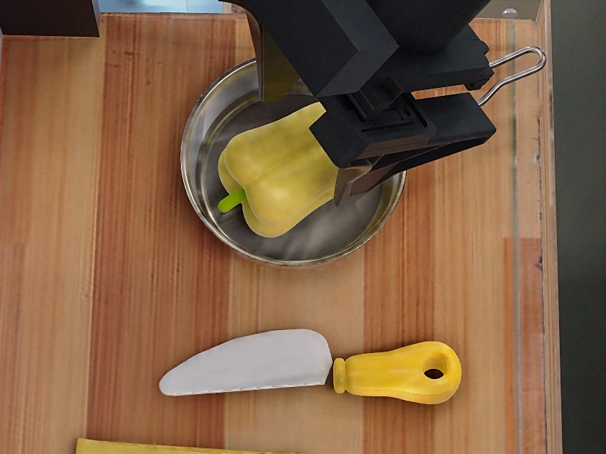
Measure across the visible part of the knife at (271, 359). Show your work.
Actual size ≈ 6.8 cm
Endpoints: (176, 367), (331, 354)
Apparent size = sqrt((331 - 176)^2 + (367 - 354)^2) = 156 px
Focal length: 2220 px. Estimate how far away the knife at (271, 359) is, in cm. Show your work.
Distance = focal length * actual size / apparent size = 2220 * 6.8 / 156 = 96.8 cm
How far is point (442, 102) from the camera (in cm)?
88.5
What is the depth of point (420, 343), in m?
0.959
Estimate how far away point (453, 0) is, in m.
0.827
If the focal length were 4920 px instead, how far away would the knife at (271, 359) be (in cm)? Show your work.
Distance = focal length * actual size / apparent size = 4920 * 6.8 / 156 = 214.5 cm
